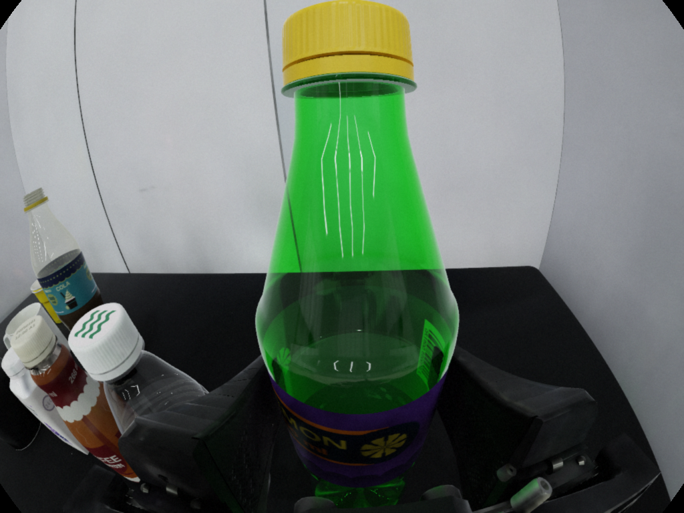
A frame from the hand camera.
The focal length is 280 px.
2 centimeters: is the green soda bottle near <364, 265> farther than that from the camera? yes
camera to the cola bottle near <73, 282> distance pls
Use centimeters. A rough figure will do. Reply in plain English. The range from the camera to the cola bottle near <73, 282> is 19 centimeters.
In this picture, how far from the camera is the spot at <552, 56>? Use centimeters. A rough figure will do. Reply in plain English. Seen from the camera, the spot at <552, 56> lies at a depth of 24 centimeters.
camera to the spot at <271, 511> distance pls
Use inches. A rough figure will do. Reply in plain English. Relative to the camera, the spot at <271, 511> sits at a depth of 6 inches.
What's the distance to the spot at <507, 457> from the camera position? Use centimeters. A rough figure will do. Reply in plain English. The estimated depth of the spot at <507, 457> from the camera is 4 centimeters.
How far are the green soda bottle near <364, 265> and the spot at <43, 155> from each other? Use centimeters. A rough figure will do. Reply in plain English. The segment joining the green soda bottle near <364, 265> and the spot at <43, 155> has a length of 81 centimeters.
